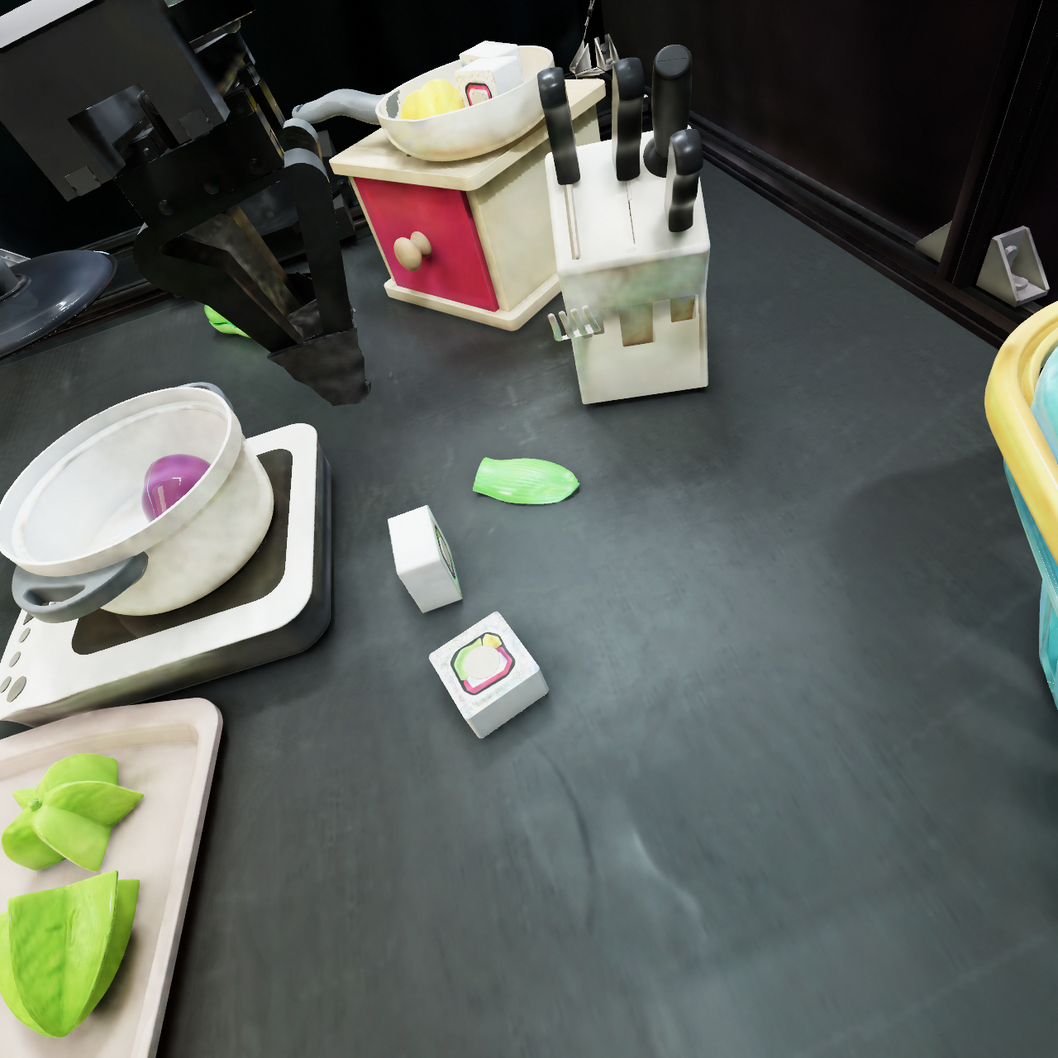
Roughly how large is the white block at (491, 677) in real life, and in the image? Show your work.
Real size ≈ 4.2 cm
Opposite edges: (462, 633), (516, 714)
Size in pixels = √((516 − 462)² + (714 − 633)²) = 97 px
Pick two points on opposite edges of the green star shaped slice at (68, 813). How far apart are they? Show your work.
Real size ≈ 4.0 cm
Opposite edges: (26, 787), (109, 838)
Size in pixels = √((109 − 26)² + (838 − 787)²) = 97 px
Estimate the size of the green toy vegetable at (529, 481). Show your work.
Real size ≈ 6.0 cm
Opposite edges: (475, 479), (579, 483)
Size in pixels = √((579 − 475)² + (483 − 479)²) = 104 px
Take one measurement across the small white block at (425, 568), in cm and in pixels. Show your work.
Real size ≈ 5.0 cm
Opposite edges: (405, 512), (440, 607)
Size in pixels = √((440 − 405)² + (607 − 512)²) = 101 px
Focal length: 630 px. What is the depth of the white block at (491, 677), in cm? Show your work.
Depth = focal length × real size / size in pixels = 630 × 4.2 / 97 = 27.3 cm
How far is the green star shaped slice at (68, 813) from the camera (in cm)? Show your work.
Depth = focal length × real size / size in pixels = 630 × 4.0 / 97 = 26.0 cm
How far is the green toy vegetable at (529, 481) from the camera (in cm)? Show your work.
Depth = focal length × real size / size in pixels = 630 × 6.0 / 104 = 36.3 cm
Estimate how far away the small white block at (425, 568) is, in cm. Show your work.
Depth = focal length × real size / size in pixels = 630 × 5.0 / 101 = 31.2 cm
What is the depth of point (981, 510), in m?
0.29
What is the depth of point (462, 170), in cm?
38.9
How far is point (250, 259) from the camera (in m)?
0.22
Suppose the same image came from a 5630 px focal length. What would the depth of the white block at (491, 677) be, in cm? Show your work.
Depth = focal length × real size / size in pixels = 5630 × 4.2 / 97 = 243.8 cm
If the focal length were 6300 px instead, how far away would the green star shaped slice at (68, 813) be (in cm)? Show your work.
Depth = focal length × real size / size in pixels = 6300 × 4.0 / 97 = 259.8 cm
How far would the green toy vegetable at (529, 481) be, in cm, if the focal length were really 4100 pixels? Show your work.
Depth = focal length × real size / size in pixels = 4100 × 6.0 / 104 = 236.5 cm
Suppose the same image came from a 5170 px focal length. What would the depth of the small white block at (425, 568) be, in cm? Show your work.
Depth = focal length × real size / size in pixels = 5170 × 5.0 / 101 = 255.9 cm
